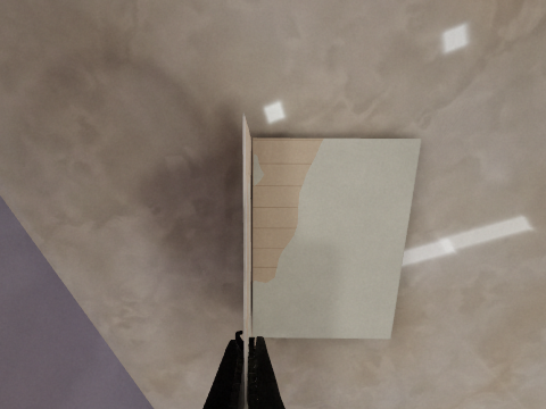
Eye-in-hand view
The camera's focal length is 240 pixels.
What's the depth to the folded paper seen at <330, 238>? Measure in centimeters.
14.7
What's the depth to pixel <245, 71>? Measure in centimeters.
12.4
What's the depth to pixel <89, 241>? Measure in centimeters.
15.1
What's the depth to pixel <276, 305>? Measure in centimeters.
15.5
